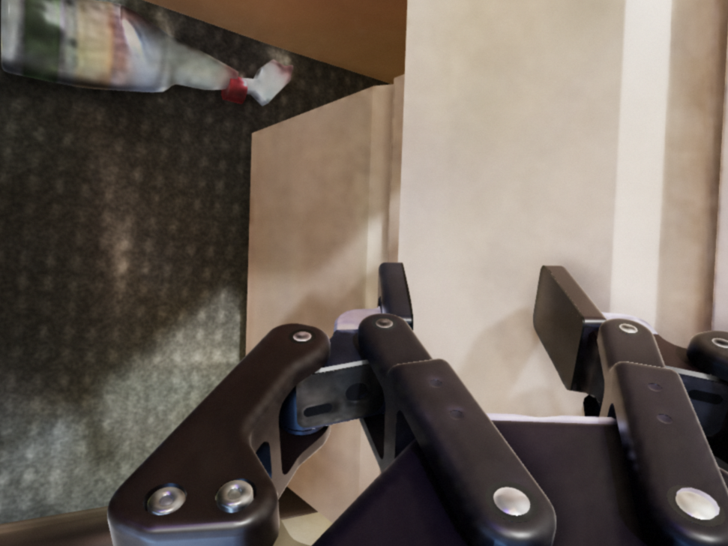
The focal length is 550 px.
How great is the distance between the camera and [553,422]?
3.91 inches

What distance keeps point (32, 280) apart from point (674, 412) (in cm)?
66.9

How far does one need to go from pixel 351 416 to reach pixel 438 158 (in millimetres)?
130

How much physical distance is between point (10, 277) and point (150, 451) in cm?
26.6

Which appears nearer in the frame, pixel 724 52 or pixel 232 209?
pixel 724 52

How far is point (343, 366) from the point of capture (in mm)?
120

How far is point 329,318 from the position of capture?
1.674ft

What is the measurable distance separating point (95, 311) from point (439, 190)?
557 millimetres

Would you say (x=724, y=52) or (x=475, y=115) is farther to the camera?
(x=475, y=115)

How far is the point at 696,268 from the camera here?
6.02 inches

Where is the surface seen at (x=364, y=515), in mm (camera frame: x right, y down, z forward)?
(0, 35, 79)

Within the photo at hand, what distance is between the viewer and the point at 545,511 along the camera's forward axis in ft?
0.237

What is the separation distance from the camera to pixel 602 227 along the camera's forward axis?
164 mm

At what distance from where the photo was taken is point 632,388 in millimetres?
97

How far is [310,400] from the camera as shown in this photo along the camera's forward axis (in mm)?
120

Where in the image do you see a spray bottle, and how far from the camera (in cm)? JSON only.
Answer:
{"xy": [37, 26], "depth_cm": 55.6}

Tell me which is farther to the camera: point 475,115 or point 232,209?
point 232,209

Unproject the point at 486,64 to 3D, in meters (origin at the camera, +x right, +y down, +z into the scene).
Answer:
(0.045, -0.077, 0.202)
